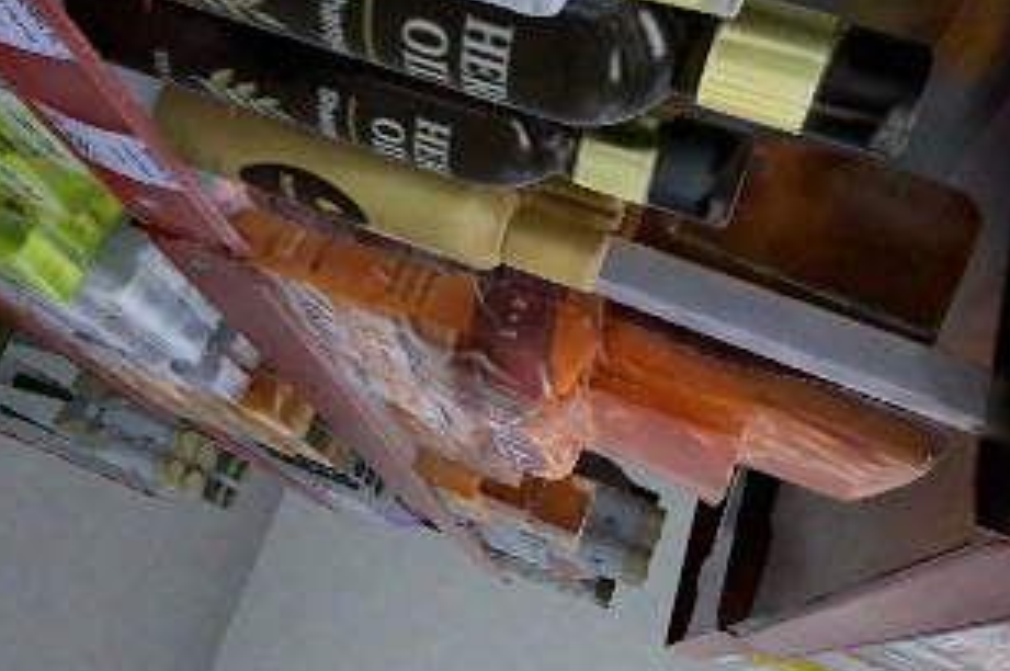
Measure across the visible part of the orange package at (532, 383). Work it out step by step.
Real size ≈ 23.7 cm
Edges: (293, 310), (881, 490)
Size in the image = sqrt((881 - 293)^2 + (490 - 310)^2) = 615 px
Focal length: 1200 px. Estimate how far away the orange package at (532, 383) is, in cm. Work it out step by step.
Depth = focal length * real size / size in the image = 1200 * 23.7 / 615 = 46.2 cm
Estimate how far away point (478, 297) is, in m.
0.45
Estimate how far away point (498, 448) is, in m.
0.58
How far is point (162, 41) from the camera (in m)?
0.32
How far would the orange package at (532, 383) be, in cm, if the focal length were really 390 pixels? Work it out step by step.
Depth = focal length * real size / size in the image = 390 * 23.7 / 615 = 15.0 cm
